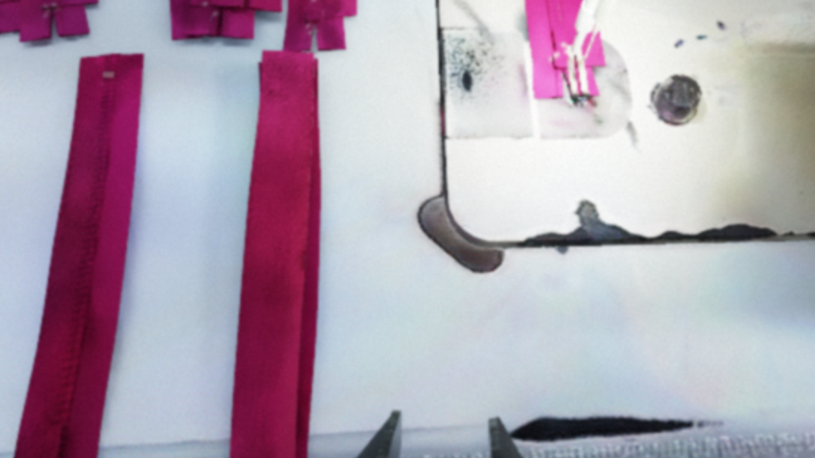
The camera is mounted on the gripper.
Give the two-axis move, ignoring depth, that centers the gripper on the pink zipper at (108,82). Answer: left 0.164m / up 0.106m
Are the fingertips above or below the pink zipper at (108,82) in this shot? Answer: below
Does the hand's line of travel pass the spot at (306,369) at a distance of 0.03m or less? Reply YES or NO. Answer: NO
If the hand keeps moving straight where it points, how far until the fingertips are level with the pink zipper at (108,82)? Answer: 0.118m
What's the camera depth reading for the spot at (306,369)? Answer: 0.201m
